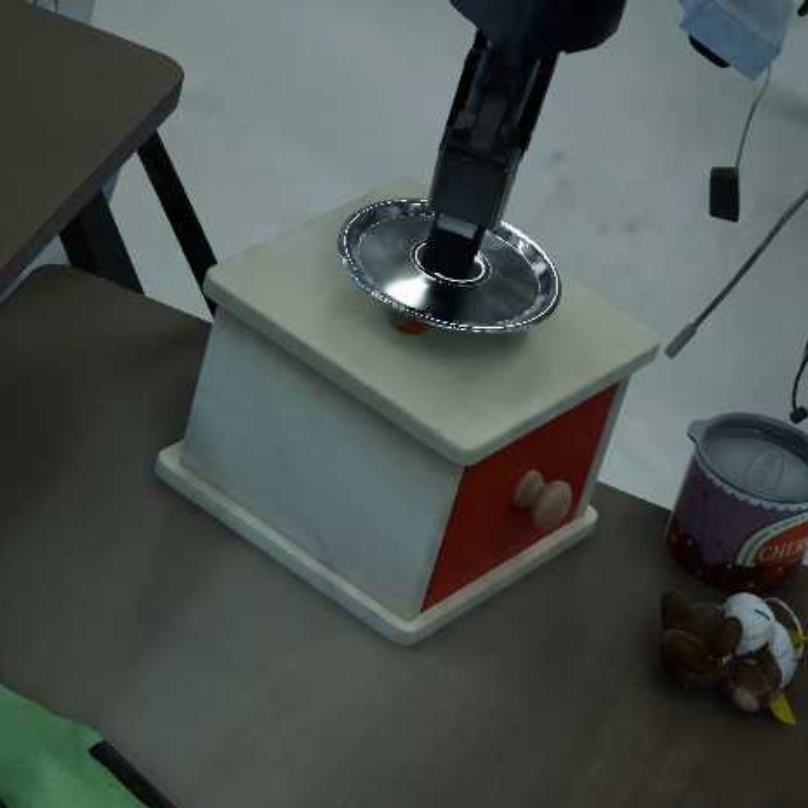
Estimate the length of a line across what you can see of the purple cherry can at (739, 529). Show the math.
Physical size ≈ 6.2 cm
Edge pixels: (674, 506), (804, 552)
Size in the image = √((804 - 674)² + (552 - 506)²) = 138 px
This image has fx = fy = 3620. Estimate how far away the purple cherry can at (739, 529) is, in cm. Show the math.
Distance = focal length · physical size / size in the image = 3620 · 6.2 / 138 = 162.6 cm
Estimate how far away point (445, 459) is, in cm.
150.4
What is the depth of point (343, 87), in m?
3.369
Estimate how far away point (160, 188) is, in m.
1.694
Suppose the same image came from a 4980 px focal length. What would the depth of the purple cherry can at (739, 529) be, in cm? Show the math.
Distance = focal length · physical size / size in the image = 4980 · 6.2 / 138 = 223.7 cm
